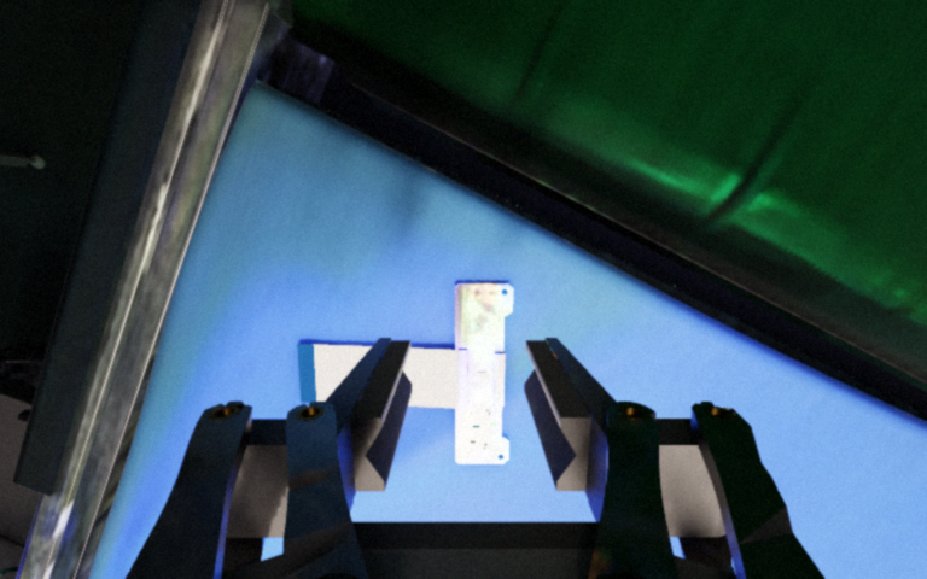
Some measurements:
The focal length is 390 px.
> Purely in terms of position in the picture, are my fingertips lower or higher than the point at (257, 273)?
In the picture, the fingertips appear lower than the point at (257, 273).
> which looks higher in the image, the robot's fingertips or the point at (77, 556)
The robot's fingertips are higher in the image.
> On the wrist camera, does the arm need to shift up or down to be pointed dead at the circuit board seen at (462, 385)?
Down.
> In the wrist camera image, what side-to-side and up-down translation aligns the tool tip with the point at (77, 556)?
I'd say 29.0 centimeters left and 19.6 centimeters down.
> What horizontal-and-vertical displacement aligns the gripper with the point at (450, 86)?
About 0.9 centimeters left and 12.9 centimeters up.
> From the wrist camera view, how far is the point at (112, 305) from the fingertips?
My estimate: 24.6 centimeters.
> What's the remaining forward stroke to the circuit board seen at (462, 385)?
That'd be 6.8 centimeters.
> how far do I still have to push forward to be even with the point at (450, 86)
10.6 centimeters or so.
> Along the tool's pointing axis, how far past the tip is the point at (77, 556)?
9.7 centimeters from the fingertips.
